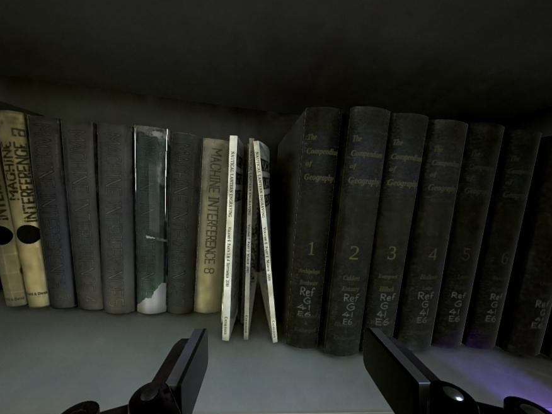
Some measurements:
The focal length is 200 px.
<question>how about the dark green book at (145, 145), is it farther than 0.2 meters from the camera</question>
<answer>Yes.</answer>
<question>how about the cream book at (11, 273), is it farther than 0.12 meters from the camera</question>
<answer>Yes.</answer>
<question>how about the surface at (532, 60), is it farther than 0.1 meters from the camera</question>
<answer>Yes.</answer>
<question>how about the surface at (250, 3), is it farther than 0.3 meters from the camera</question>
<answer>No.</answer>
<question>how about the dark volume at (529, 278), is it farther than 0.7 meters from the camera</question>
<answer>No.</answer>
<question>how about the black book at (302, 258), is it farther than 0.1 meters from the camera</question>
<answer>Yes.</answer>
